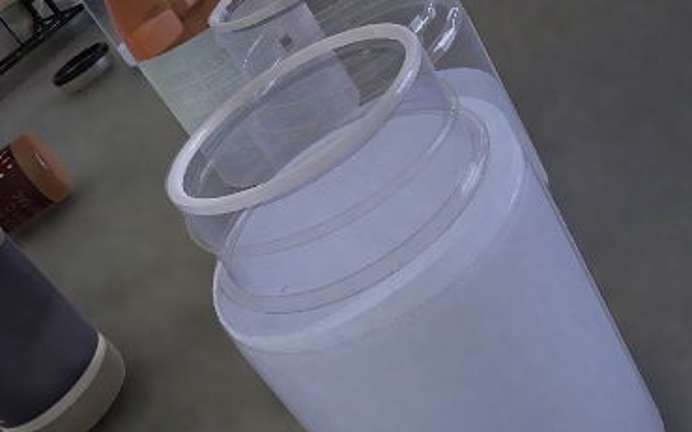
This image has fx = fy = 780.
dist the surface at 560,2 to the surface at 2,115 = 23.6in
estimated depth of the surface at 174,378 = 9.0in
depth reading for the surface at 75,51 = 30.9in
